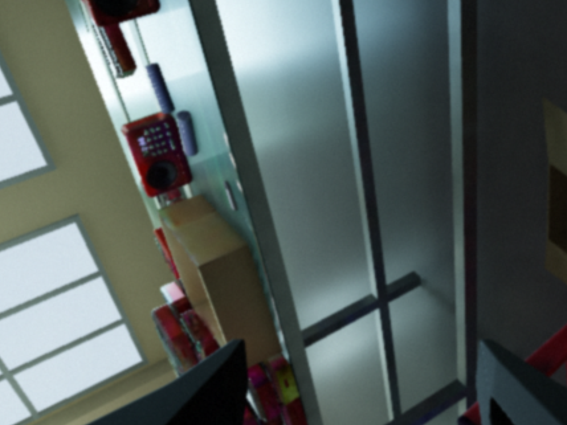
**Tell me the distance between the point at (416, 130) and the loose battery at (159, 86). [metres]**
1.05 m

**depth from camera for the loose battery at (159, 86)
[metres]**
0.82 m

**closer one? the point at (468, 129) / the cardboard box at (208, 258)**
the cardboard box at (208, 258)

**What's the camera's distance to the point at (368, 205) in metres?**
1.82 m

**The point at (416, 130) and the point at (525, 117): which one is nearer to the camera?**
the point at (525, 117)

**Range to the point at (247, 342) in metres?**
0.81 m

